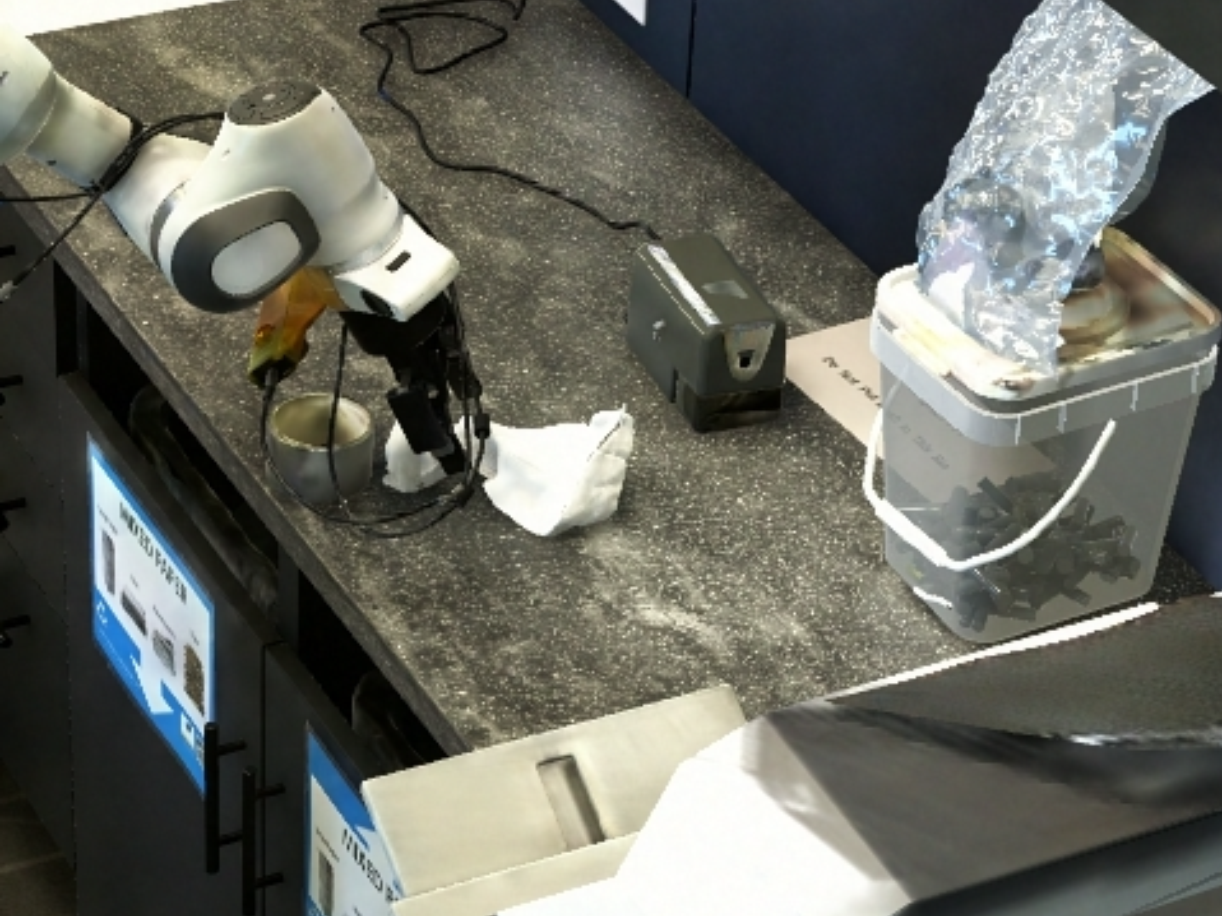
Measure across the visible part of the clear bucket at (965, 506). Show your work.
True size: about 24.3 cm
Edge pixels: (865, 467), (1173, 502)
Apparent size = sqrt((1173 - 865)^2 + (502 - 467)^2) = 310 px
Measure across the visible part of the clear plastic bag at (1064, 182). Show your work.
True size: about 13.8 cm
Edge pixels: (967, 130), (1127, 215)
Apparent size = sqrt((1127 - 967)^2 + (215 - 130)^2) = 181 px
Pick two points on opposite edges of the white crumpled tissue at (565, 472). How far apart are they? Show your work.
True size: about 11.4 cm
Edge pixels: (484, 483), (627, 464)
Apparent size = sqrt((627 - 484)^2 + (483 - 464)^2) = 144 px
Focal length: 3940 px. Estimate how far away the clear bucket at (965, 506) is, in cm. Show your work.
Distance from the camera = focal length * true size / apparent size = 3940 * 24.3 / 310 = 308.8 cm
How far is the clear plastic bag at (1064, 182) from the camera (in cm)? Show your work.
Distance from the camera = focal length * true size / apparent size = 3940 * 13.8 / 181 = 300.4 cm
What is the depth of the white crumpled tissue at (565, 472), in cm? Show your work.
Distance from the camera = focal length * true size / apparent size = 3940 * 11.4 / 144 = 311.9 cm
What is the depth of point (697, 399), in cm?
325.0
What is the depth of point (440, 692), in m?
2.937
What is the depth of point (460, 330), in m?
3.095
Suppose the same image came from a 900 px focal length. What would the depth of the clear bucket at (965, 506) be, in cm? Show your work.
Distance from the camera = focal length * true size / apparent size = 900 * 24.3 / 310 = 70.5 cm
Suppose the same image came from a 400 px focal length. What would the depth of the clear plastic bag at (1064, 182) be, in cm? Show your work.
Distance from the camera = focal length * true size / apparent size = 400 * 13.8 / 181 = 30.5 cm
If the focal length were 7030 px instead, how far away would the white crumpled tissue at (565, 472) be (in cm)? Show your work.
Distance from the camera = focal length * true size / apparent size = 7030 * 11.4 / 144 = 556.5 cm
